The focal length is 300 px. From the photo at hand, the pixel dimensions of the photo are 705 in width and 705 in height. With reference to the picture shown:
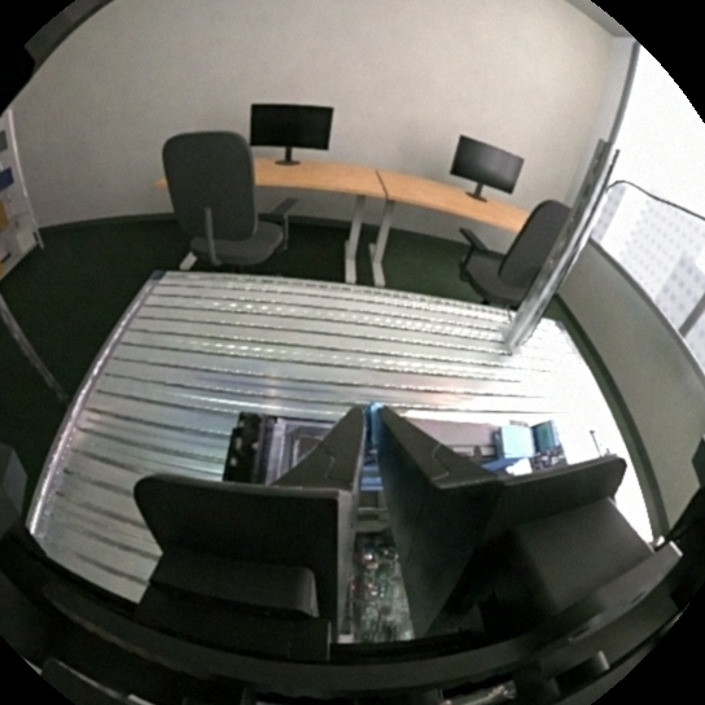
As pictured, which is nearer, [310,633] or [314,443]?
[310,633]

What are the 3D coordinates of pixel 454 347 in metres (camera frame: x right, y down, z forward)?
(0.225, -0.010, 0.640)

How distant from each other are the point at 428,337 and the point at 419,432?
0.575m

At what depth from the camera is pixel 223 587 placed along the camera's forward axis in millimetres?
29

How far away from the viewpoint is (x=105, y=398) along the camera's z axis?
15.44 inches

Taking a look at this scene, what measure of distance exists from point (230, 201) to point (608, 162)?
4.324 feet

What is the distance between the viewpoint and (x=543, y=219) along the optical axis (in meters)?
1.105

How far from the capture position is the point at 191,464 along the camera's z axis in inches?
14.33

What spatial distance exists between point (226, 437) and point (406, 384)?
320 mm

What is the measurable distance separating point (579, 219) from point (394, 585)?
2.168 ft

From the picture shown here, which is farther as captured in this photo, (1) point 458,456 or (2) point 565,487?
(1) point 458,456

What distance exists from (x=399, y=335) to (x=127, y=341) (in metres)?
0.564

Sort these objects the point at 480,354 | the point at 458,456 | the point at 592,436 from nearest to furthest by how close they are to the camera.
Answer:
the point at 458,456, the point at 592,436, the point at 480,354

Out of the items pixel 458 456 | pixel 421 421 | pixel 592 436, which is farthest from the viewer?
pixel 592 436

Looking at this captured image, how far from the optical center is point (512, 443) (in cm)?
12.8

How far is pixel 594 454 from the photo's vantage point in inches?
11.18

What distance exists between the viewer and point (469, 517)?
37 millimetres

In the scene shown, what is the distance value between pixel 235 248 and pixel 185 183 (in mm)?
446

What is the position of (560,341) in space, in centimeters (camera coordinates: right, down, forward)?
(61.3, -3.2, 74.1)

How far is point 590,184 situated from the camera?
1.246ft

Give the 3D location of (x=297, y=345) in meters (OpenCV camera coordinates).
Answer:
(-0.105, -0.014, 0.566)

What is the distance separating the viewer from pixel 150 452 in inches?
14.08

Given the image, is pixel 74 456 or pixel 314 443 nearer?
pixel 314 443
